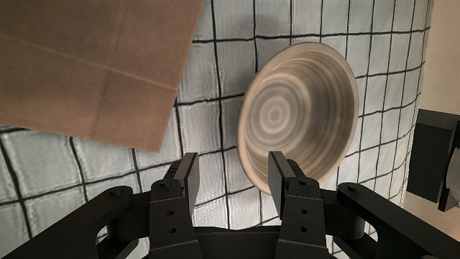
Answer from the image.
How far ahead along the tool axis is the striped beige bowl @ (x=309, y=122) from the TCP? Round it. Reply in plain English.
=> Projected onto the approach axis, the distance from the fingertips to the striped beige bowl @ (x=309, y=122) comes to 13 centimetres.
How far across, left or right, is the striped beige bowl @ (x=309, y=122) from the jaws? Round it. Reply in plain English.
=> To be in line with the striped beige bowl @ (x=309, y=122), the fingertips should slide 8 centimetres right.
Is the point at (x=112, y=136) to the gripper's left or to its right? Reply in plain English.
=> Aligning the TCP with the point at (x=112, y=136) requires a shift to the left.
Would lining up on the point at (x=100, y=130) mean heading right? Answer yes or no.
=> No
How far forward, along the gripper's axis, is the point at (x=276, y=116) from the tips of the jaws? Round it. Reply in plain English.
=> Depth-wise, along the approach, the point at (x=276, y=116) lies in front of the fingers by 11 centimetres.
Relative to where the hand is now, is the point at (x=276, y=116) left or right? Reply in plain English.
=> To grasp the point at (x=276, y=116), the jaws have to slide right.
